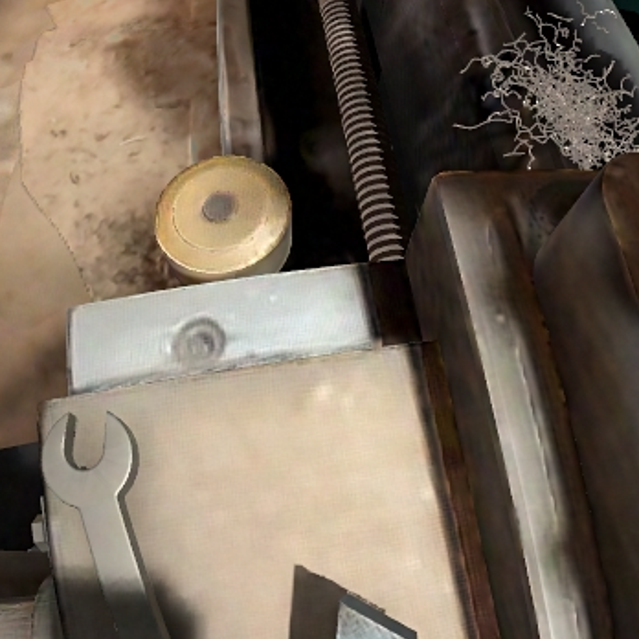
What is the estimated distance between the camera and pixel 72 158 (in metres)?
1.04

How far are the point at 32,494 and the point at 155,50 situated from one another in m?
0.90

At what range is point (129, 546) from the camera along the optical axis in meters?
0.11

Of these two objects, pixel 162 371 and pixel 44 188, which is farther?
pixel 44 188

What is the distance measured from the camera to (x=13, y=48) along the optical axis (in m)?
1.17

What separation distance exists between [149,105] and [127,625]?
44.78 inches

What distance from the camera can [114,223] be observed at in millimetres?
992

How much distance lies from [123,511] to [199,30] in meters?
1.27

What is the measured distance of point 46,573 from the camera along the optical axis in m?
0.57

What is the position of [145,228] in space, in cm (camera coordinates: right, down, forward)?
(-29.8, -16.0, 98.8)

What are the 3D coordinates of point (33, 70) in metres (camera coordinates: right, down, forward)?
(-0.631, -0.557, 1.137)

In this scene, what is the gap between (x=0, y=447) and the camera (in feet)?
2.77

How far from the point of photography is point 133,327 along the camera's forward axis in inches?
6.17

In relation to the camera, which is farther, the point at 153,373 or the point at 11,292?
the point at 11,292

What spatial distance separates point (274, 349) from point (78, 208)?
971 millimetres

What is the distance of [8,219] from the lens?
99.6 centimetres

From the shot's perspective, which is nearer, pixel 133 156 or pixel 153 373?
pixel 153 373
